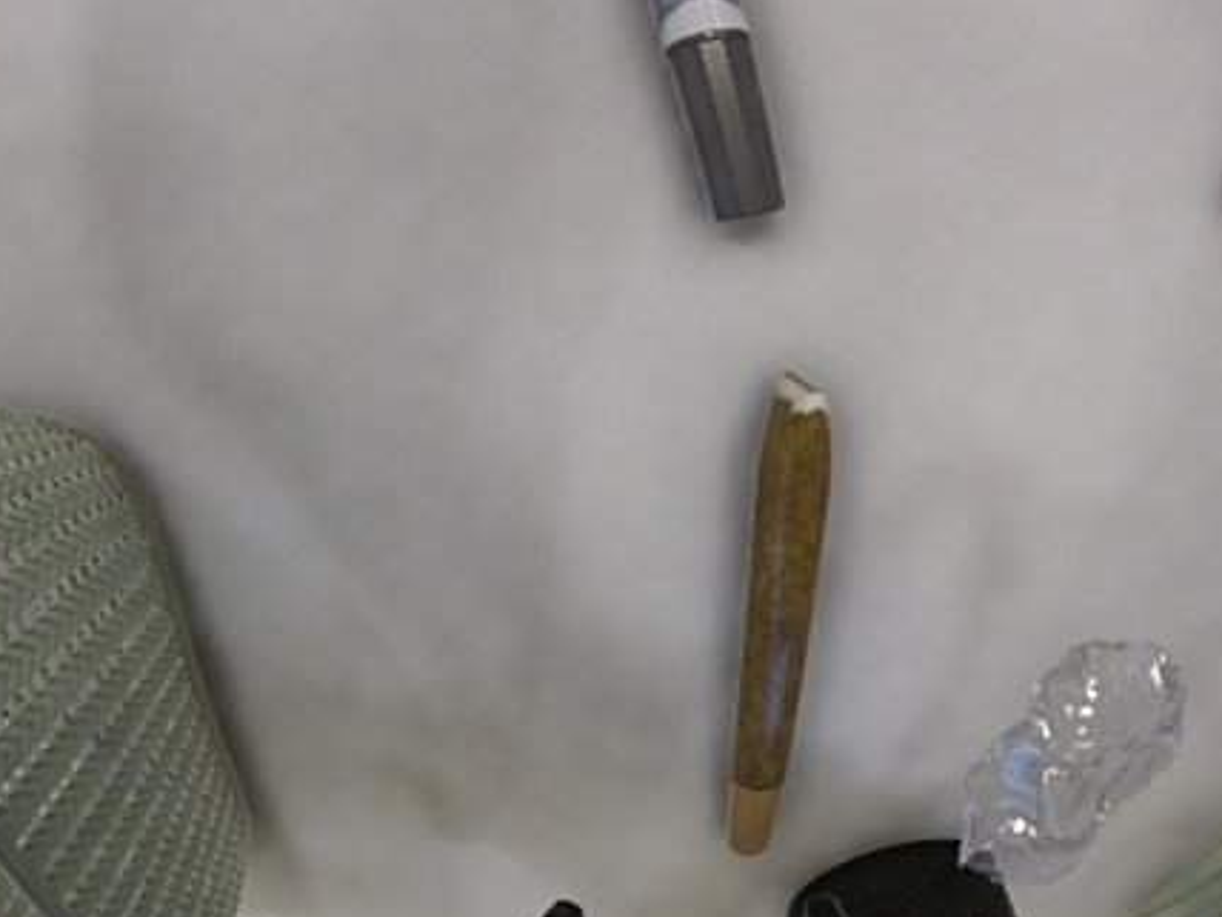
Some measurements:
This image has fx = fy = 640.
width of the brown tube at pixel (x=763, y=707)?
1.3 centimetres

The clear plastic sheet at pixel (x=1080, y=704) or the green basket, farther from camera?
the clear plastic sheet

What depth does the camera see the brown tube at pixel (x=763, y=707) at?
13.3 centimetres

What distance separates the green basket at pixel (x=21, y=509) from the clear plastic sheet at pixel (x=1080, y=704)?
24.6 centimetres

